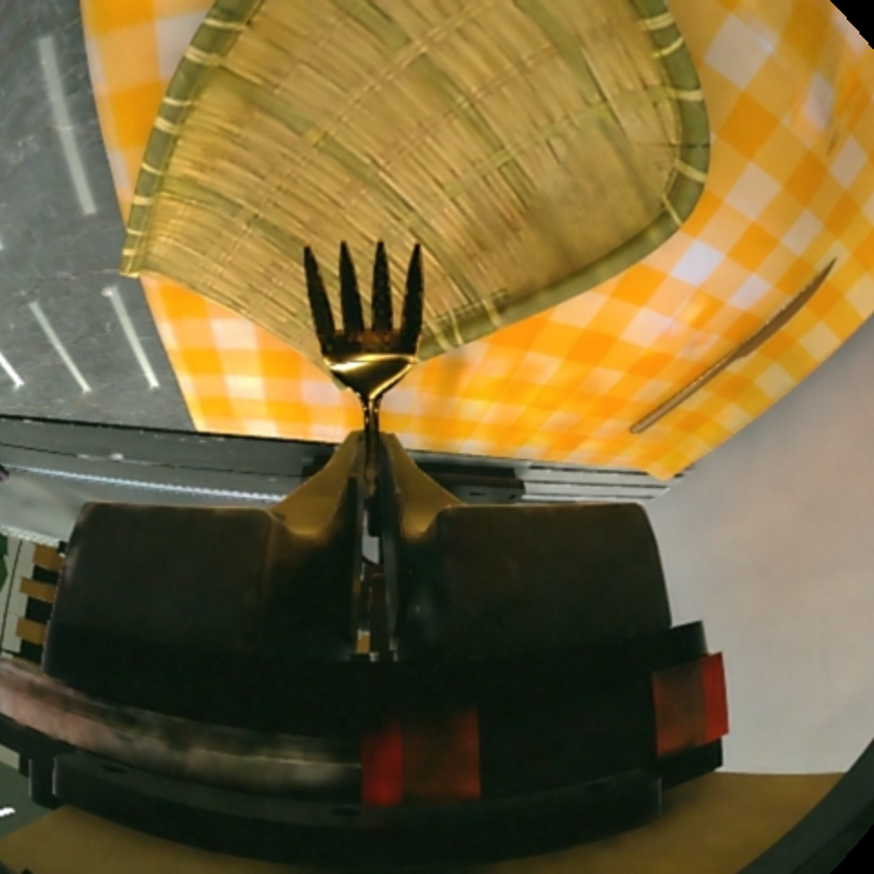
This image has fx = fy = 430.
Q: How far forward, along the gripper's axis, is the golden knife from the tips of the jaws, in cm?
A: 8.8
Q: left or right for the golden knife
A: right
